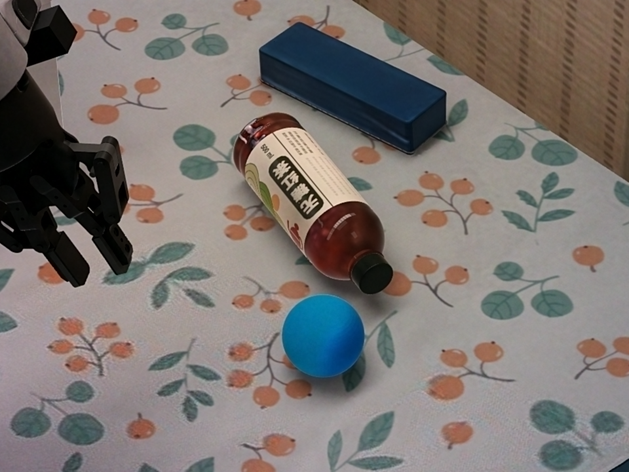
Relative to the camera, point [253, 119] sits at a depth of 2.17 m.
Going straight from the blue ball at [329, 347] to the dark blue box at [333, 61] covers 0.36 m.
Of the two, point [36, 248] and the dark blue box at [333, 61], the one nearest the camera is point [36, 248].
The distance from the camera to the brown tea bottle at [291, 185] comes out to 2.11 m.
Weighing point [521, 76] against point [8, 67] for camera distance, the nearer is point [8, 67].
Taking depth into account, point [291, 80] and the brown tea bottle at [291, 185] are 0.19 m apart.
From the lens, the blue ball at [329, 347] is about 1.99 m away.
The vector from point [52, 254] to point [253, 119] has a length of 0.35 m.
